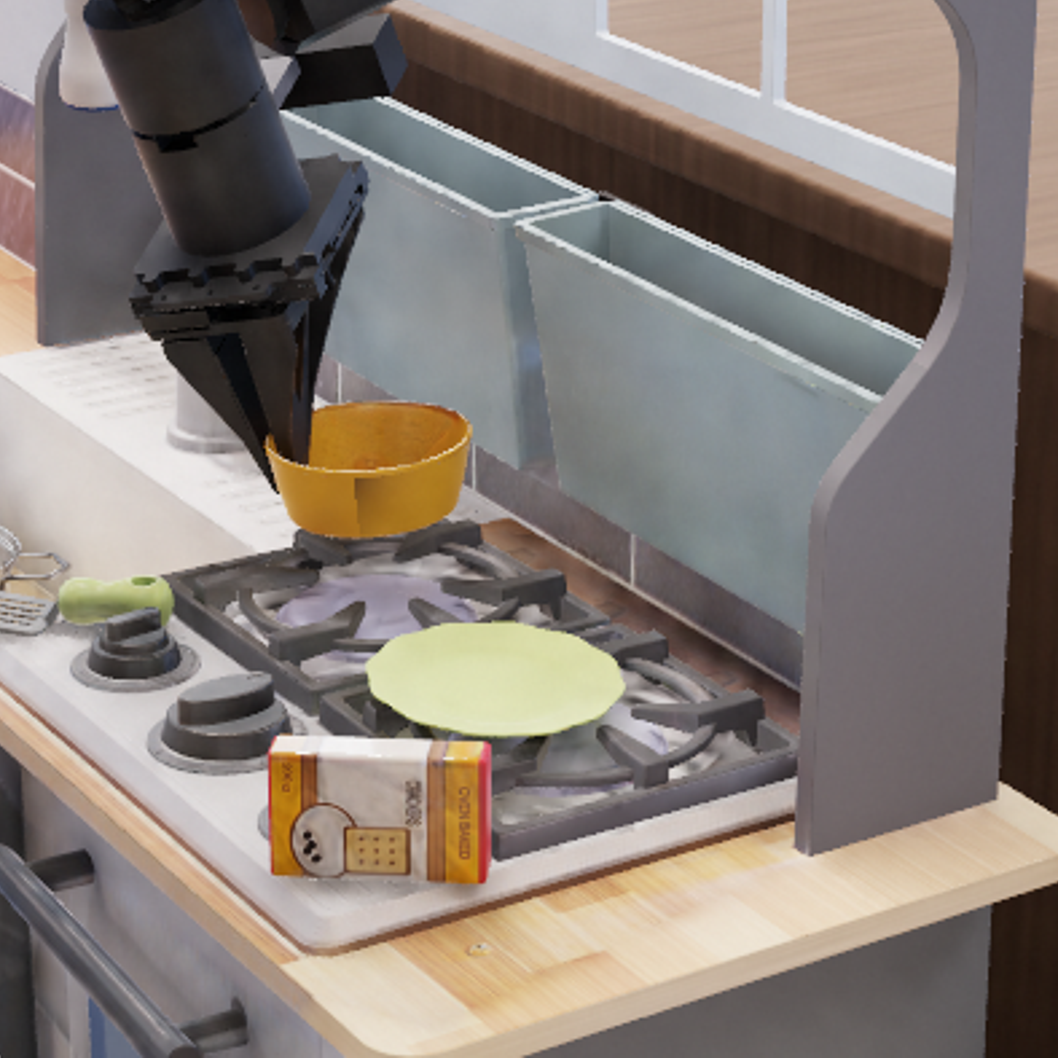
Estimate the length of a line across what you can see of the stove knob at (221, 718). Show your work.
Actual size ~ 4.5 cm
Edges: (164, 725), (287, 711)
Apparent size = sqrt((287 - 164)**2 + (725 - 711)**2) = 124 px
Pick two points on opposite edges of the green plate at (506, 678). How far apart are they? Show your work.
Actual size ~ 9.3 cm
Edges: (371, 680), (622, 680)
Apparent size = 622 - 371 = 251 px
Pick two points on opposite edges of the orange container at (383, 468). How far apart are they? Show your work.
Actual size ~ 7.6 cm
Edges: (271, 468), (463, 468)
Apparent size = 463 - 271 = 192 px
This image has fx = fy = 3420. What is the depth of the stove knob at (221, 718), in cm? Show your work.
Depth = focal length * actual size / apparent size = 3420 * 4.5 / 124 = 124.1 cm
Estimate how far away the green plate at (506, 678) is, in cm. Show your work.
Depth = focal length * actual size / apparent size = 3420 * 9.3 / 251 = 126.7 cm
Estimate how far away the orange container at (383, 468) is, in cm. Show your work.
Depth = focal length * actual size / apparent size = 3420 * 7.6 / 192 = 135.4 cm
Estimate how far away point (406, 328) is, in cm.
150.3
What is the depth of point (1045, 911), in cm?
149.3
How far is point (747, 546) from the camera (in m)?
1.311
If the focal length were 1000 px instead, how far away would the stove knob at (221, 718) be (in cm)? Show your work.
Depth = focal length * actual size / apparent size = 1000 * 4.5 / 124 = 36.3 cm
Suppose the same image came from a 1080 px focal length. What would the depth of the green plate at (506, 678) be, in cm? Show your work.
Depth = focal length * actual size / apparent size = 1080 * 9.3 / 251 = 40.0 cm
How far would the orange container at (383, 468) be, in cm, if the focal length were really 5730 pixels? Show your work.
Depth = focal length * actual size / apparent size = 5730 * 7.6 / 192 = 226.8 cm
